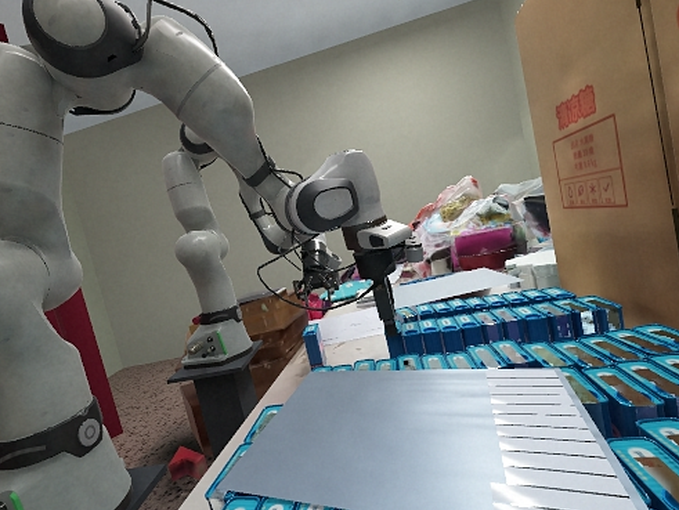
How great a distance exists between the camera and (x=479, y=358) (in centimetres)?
50.3

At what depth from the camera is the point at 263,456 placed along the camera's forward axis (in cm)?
35.2

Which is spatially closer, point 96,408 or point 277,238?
point 96,408

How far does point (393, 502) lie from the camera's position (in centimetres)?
27.0

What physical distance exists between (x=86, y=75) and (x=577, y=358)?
700 mm

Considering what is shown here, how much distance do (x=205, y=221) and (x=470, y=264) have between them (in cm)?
103.5

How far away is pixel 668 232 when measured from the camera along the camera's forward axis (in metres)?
0.535

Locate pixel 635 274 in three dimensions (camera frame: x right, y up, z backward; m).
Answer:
(0.488, -0.033, -0.626)

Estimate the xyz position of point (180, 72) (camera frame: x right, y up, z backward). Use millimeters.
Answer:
(-225, 253, -451)

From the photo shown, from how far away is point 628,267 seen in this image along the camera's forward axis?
640 millimetres

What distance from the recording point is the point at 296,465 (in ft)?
1.086

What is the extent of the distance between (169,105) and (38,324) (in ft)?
1.137

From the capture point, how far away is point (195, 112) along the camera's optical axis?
47.5 cm

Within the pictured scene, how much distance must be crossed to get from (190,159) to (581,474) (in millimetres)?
1052

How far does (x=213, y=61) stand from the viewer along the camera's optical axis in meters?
0.474

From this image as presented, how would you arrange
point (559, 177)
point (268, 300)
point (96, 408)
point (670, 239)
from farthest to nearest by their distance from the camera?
1. point (268, 300)
2. point (559, 177)
3. point (670, 239)
4. point (96, 408)

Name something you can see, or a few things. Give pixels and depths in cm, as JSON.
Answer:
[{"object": "brown cardboard box", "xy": [570, 33], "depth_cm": 67.3}, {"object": "grey label sheet", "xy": [354, 420], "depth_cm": 39.3}]

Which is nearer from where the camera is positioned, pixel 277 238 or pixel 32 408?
pixel 32 408
